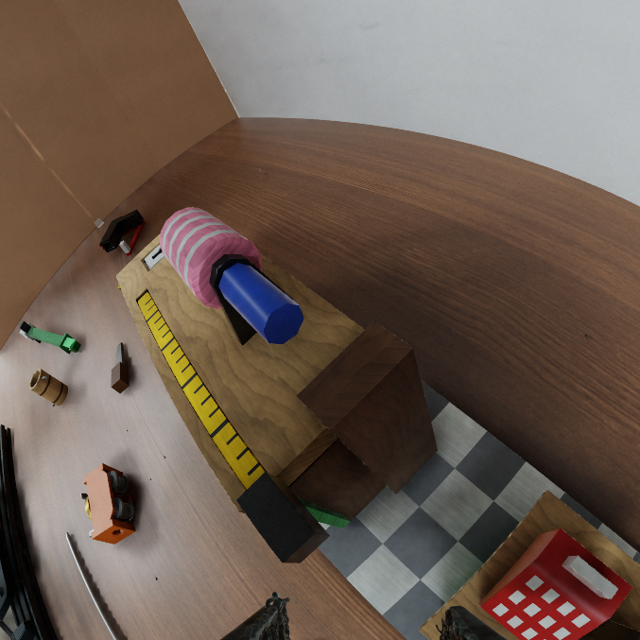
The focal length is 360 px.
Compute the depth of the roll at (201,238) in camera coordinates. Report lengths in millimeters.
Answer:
135 millimeters
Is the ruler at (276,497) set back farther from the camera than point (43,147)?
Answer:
no
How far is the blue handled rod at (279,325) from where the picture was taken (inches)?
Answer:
4 inches
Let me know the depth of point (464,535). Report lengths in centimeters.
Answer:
16 centimeters
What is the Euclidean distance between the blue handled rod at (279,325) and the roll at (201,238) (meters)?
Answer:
0.05 meters
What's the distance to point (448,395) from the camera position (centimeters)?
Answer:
22 centimeters
